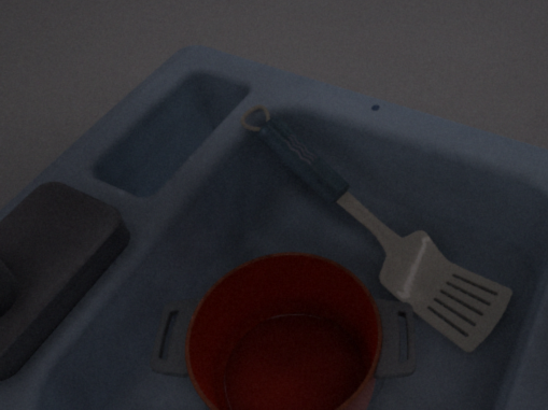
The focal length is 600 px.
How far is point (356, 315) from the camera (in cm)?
30.3
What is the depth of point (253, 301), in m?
0.313
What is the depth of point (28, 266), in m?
0.258
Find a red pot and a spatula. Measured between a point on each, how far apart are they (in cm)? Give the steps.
Red pot: at (331, 323), depth ≈ 32.1 cm
Spatula: at (411, 263), depth ≈ 33.3 cm
Offset in the image plane ≈ 5.4 cm
Depth offset = 33.3 - 32.1 = 1.2 cm
Total distance = sqrt(offset in the image plane^2 + depth offset^2) = sqrt(5.4^2 + 1.2^2) = 5.5 cm
